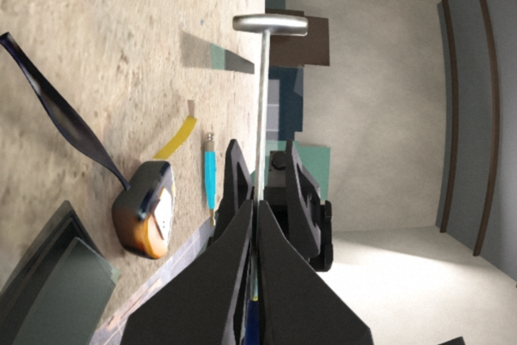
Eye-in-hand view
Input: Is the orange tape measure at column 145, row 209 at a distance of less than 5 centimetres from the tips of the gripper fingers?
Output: No
